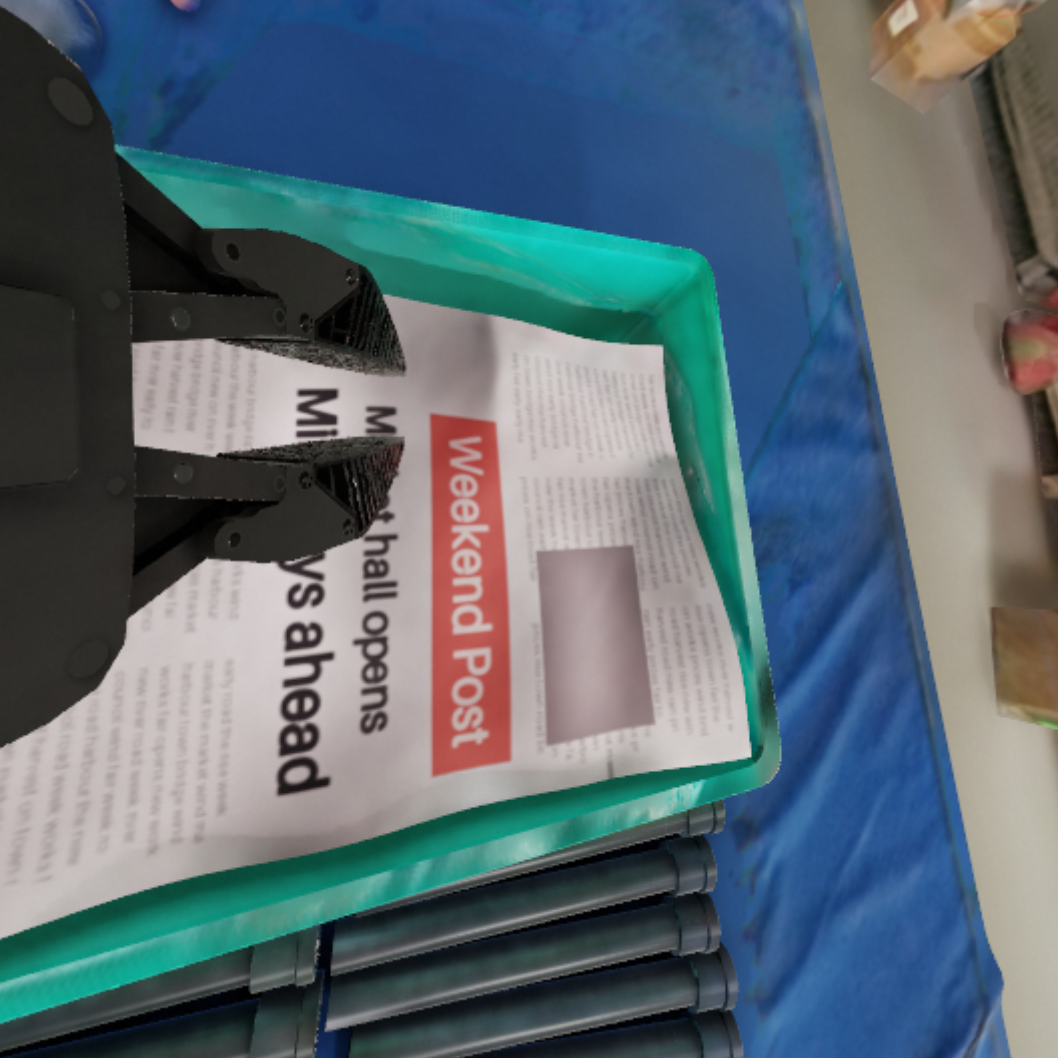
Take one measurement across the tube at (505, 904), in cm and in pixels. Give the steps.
Actual size ≈ 21.6 cm
Endpoints: (332, 948), (672, 862)
Apparent size = √((672 - 332)² + (948 - 862)²) = 351 px
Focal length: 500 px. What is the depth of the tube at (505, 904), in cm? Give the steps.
Depth = focal length · actual size / apparent size = 500 · 21.6 / 351 = 30.8 cm
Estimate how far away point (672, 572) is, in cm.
27.3
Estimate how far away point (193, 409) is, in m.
0.211
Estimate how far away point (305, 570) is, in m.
0.213
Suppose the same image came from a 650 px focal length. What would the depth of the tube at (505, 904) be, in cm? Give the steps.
Depth = focal length · actual size / apparent size = 650 · 21.6 / 351 = 40.0 cm
